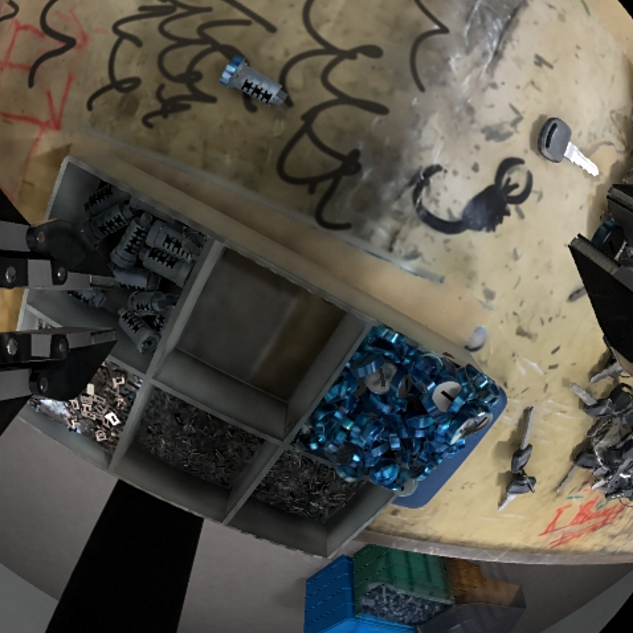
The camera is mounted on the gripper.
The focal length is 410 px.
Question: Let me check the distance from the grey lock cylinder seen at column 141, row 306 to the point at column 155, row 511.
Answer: Approximately 18.2 inches.

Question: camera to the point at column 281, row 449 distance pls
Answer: Somewhere near 8.6 inches.

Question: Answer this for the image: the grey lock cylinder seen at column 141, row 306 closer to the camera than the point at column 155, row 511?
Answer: Yes.

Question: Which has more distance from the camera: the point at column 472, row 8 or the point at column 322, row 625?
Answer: The point at column 322, row 625.

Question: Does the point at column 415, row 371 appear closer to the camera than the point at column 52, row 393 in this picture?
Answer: No.

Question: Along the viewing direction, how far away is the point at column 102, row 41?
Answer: It's 6.6 inches away.

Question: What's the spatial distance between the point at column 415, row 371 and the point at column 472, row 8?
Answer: Best guess: 7.9 inches.

